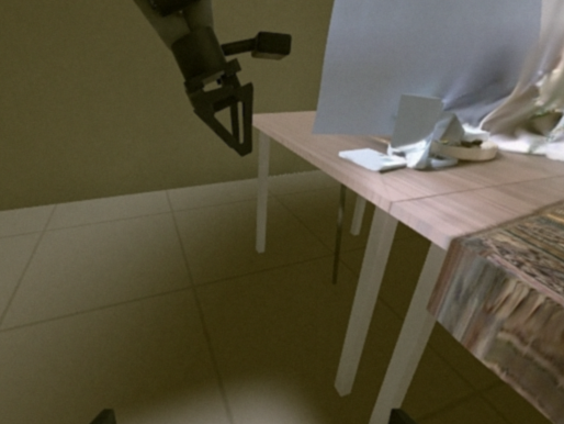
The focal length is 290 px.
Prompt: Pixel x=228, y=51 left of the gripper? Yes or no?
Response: Yes

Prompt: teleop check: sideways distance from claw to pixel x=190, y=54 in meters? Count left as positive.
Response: 0.061

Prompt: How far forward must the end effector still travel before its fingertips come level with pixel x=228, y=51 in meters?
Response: 0.330

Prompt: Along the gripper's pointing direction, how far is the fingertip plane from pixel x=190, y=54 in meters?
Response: 0.302

